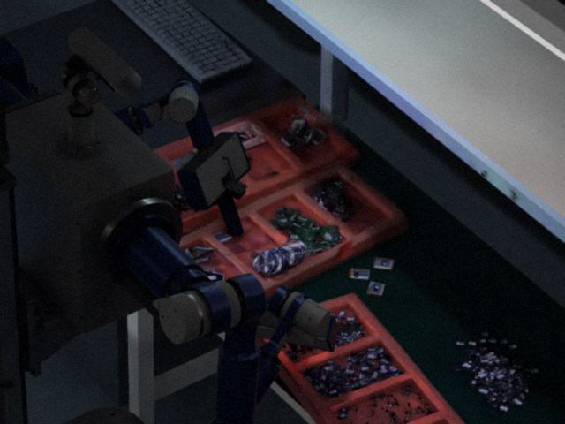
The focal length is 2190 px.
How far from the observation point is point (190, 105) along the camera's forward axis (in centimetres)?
401.7

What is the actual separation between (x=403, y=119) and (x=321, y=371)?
1.911 meters

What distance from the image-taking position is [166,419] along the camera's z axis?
486.4 centimetres

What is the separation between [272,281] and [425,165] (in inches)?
61.54

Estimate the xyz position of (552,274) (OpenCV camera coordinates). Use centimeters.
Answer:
(65.1, 15.0, 529.0)

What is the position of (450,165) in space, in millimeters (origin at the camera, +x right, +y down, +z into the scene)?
(431, -119, 5614)

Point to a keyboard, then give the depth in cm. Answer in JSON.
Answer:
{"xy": [176, 22], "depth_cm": 482.6}

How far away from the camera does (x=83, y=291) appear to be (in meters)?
3.545

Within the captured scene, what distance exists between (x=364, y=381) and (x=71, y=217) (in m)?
0.717

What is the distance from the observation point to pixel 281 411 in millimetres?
4894

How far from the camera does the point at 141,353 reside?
4585mm

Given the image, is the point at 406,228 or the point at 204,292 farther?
the point at 406,228

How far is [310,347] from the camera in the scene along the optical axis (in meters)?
3.894

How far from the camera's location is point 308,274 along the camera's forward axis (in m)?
4.161

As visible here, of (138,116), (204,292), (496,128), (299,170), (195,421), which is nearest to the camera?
(204,292)

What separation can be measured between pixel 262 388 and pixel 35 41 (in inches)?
56.52

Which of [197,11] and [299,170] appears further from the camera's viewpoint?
[197,11]

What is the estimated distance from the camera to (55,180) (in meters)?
3.489
